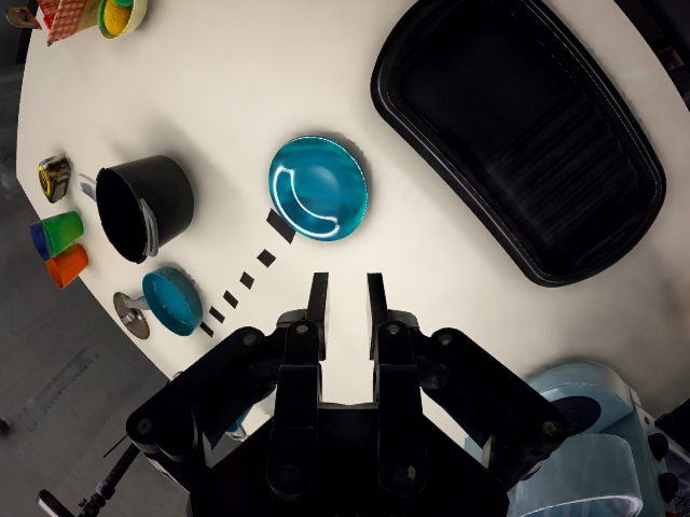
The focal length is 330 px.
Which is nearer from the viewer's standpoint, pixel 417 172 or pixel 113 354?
pixel 417 172

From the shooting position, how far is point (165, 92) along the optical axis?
316 millimetres

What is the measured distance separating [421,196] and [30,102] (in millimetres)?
798

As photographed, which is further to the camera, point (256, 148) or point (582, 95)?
point (256, 148)

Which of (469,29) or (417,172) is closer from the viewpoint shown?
(469,29)

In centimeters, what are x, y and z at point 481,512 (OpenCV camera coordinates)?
(3.2, 6.0, 5.8)

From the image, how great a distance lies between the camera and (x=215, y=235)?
385 mm

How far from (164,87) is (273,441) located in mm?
396

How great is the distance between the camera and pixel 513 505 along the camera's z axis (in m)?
0.17

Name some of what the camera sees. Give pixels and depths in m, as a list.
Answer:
- black baking tray [449,98]: 0.234 m
- black pot [126,207]: 0.370 m
- shiny teal disc [303,167]: 0.301 m
- teal frying pan [178,310]: 0.487 m

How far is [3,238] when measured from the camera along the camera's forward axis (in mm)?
685

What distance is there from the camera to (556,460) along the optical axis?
0.17 m

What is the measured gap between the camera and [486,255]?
28.6cm

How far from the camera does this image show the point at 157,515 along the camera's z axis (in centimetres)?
60.3

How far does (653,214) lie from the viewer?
184mm

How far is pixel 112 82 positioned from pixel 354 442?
504mm

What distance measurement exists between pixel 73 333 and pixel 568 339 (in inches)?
45.35

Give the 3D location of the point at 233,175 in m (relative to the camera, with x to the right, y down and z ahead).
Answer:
(-0.120, -0.090, 0.337)
